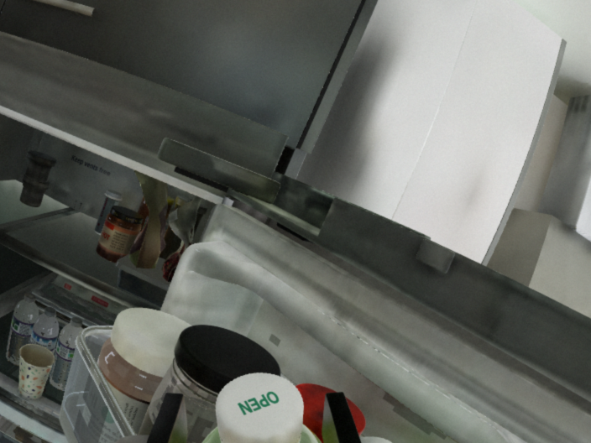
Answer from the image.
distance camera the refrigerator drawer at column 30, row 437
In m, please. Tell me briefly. That's 0.687 m.
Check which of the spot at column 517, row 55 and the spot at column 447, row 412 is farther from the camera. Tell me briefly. That would be the spot at column 517, row 55.
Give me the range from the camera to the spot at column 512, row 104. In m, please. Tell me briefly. Maybe 0.924 m.
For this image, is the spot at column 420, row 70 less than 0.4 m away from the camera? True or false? false
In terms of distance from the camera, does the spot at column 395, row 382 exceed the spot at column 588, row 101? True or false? false
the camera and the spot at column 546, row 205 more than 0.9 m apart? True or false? true
